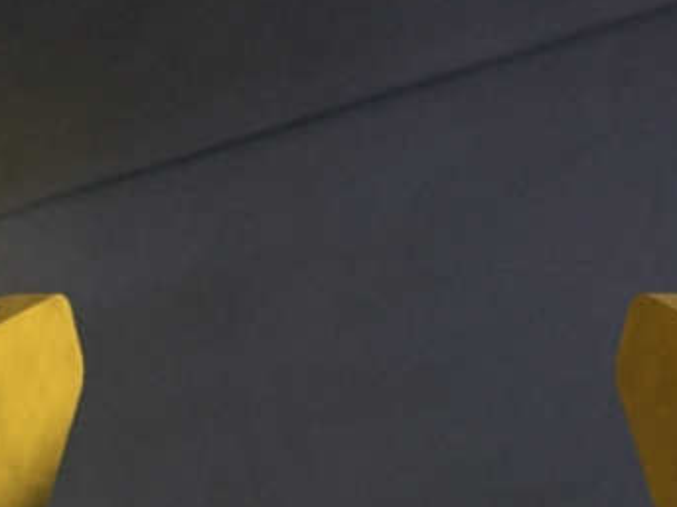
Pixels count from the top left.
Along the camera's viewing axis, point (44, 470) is 9 cm out.
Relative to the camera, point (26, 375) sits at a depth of 8 cm.
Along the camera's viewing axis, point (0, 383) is 8 cm out.
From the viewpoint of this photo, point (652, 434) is 9 cm away.
